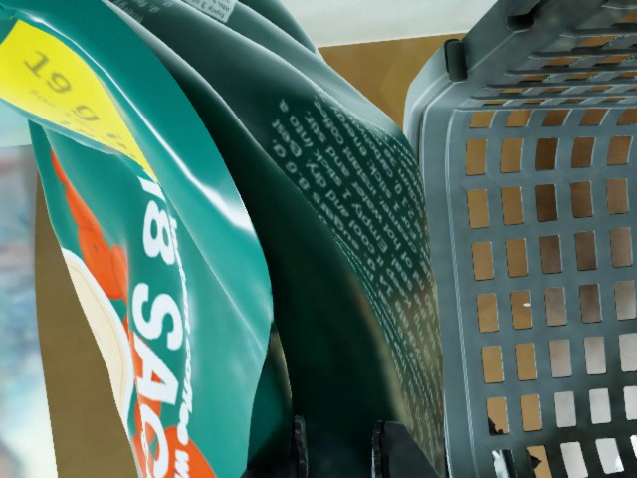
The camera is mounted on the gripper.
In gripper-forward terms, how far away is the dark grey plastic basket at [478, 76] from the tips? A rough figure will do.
approx. 26 cm
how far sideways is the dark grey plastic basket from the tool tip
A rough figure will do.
right: 6 cm
